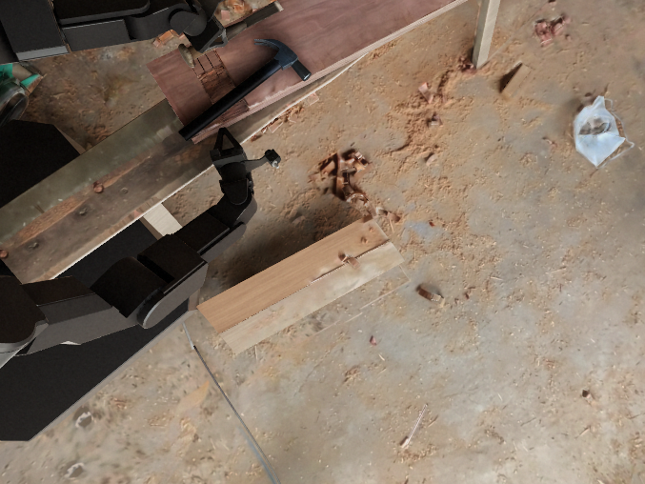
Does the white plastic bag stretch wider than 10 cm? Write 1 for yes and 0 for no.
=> 1
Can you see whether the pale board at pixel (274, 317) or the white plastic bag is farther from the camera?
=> The white plastic bag, it's more distant.
